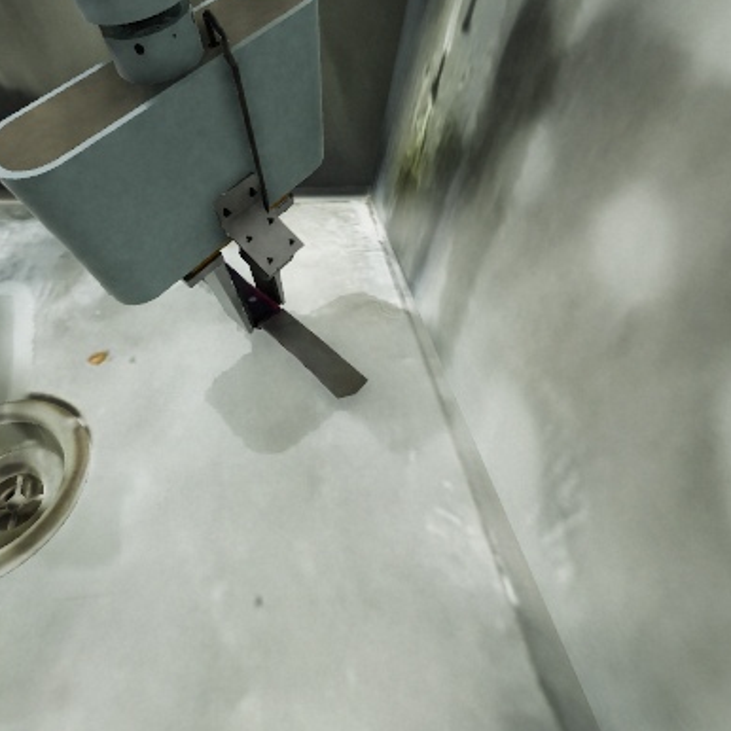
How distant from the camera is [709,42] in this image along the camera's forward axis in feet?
0.448

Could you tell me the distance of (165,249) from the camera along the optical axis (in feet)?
0.547

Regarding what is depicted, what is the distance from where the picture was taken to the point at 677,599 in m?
0.168

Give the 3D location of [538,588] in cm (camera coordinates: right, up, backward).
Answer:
(7.8, -11.1, -23.7)

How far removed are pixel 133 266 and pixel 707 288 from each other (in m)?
0.211

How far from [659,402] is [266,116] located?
195mm

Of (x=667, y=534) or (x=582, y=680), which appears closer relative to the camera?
(x=667, y=534)

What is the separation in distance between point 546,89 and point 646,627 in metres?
0.227

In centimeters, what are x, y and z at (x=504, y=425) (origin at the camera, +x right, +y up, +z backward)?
(6.9, -3.0, -25.1)

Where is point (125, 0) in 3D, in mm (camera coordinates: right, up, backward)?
(-79, 119, -102)

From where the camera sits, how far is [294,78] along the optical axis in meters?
0.170

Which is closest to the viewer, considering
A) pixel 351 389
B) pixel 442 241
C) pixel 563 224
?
pixel 563 224

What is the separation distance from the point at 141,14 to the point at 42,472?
289 mm

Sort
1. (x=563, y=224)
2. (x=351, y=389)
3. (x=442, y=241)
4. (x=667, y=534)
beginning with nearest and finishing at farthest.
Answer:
(x=667, y=534), (x=563, y=224), (x=351, y=389), (x=442, y=241)

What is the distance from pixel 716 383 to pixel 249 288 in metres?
0.264

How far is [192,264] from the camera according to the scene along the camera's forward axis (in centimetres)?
18.7

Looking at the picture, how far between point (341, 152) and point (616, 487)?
0.387 m

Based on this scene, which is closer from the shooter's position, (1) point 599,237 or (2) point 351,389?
(1) point 599,237

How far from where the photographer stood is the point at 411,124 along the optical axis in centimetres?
33.7

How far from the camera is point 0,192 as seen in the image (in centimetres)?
33.6

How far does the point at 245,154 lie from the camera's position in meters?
0.172

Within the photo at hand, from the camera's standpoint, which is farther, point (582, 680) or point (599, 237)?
point (582, 680)

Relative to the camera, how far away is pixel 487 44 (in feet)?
0.765
